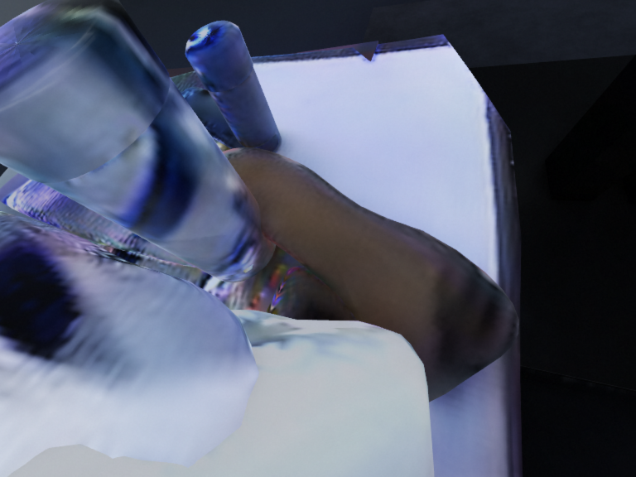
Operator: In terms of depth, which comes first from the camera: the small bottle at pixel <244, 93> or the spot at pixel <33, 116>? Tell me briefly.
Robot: That would be the spot at pixel <33, 116>.
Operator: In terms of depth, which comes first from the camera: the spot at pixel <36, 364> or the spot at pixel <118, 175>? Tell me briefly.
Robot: That would be the spot at pixel <36, 364>.
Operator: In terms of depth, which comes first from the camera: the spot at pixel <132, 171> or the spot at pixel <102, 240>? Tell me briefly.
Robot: That would be the spot at pixel <132, 171>.
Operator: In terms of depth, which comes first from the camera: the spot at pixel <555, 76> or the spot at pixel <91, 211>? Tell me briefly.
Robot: That would be the spot at pixel <91, 211>.
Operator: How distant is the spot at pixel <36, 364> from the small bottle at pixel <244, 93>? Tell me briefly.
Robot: approx 19.2 centimetres
